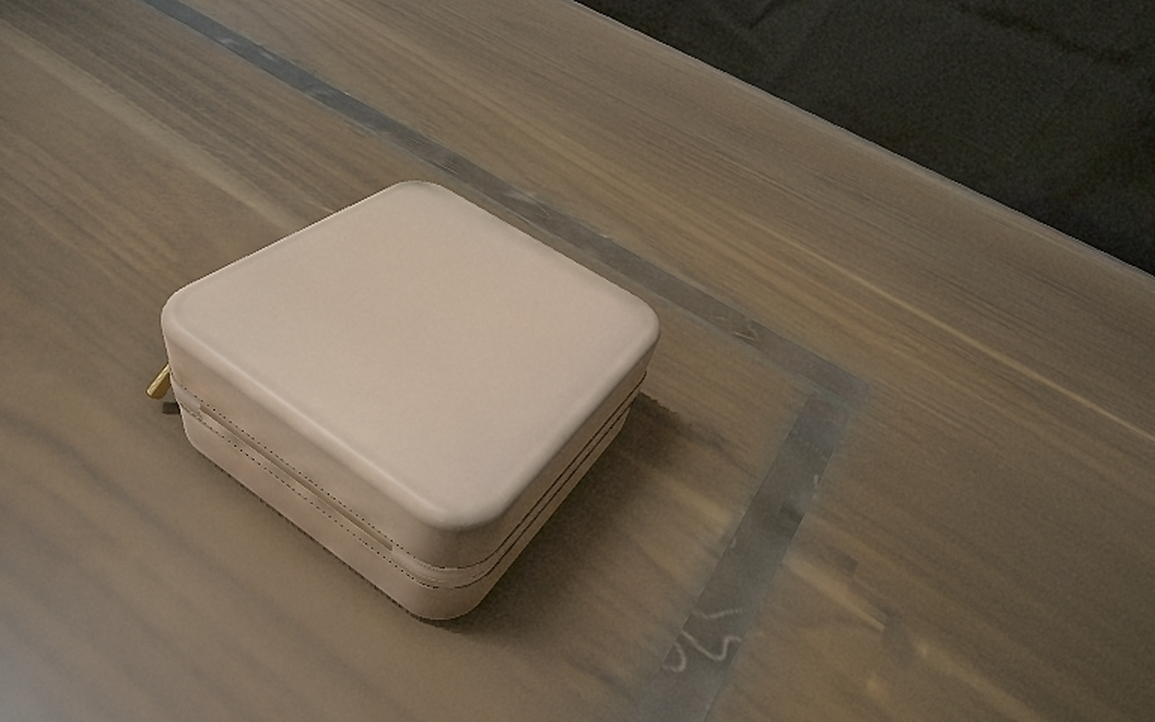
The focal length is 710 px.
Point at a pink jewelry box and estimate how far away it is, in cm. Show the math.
Pixel: (491, 370)
Edges: (257, 251), (571, 490)
Size in the image = √((571 - 257)² + (490 - 251)²) = 395 px
Real size ≈ 10.4 cm
Distance from the camera = focal length × real size / size in the image = 710 × 10.4 / 395 = 18.7 cm
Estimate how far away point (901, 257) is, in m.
0.37
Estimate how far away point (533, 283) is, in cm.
20.6
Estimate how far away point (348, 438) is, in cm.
15.4
